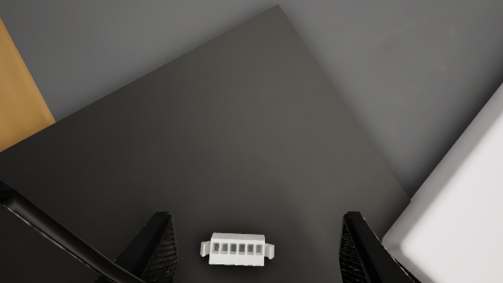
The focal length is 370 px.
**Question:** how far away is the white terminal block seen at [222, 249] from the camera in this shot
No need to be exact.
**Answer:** 16 cm.

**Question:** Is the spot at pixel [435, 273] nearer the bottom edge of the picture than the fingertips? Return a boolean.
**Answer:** True.

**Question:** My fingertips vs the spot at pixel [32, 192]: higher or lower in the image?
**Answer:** Lower.

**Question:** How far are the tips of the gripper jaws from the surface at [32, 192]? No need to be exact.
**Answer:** 11 cm.

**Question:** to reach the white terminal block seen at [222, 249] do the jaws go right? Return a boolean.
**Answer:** False

